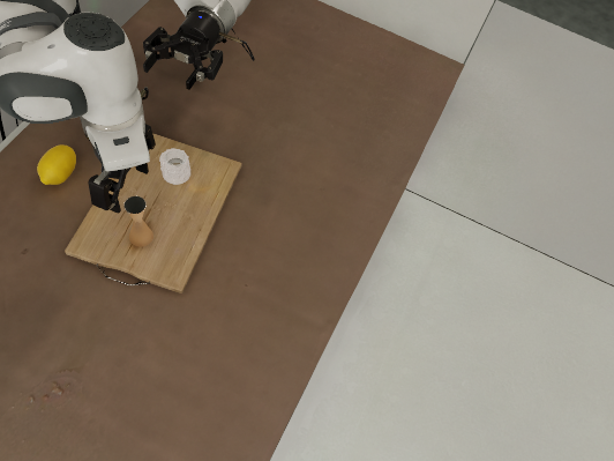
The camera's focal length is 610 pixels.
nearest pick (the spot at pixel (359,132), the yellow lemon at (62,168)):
The yellow lemon at (62,168)
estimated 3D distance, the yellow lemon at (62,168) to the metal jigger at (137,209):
0.2 metres
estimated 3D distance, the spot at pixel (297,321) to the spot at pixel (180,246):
0.3 metres
